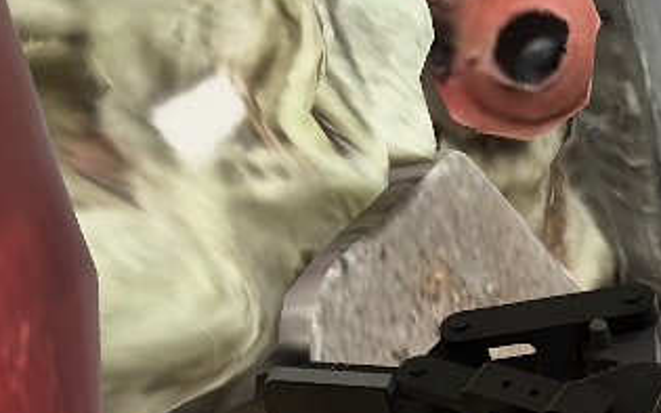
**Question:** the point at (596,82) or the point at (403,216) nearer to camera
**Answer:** the point at (403,216)

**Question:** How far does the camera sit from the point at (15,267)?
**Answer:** 1.22 m

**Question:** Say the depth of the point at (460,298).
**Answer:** 1.63 m

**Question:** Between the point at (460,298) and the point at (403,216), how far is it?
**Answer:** 0.04 m

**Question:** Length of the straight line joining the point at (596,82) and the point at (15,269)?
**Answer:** 0.68 m

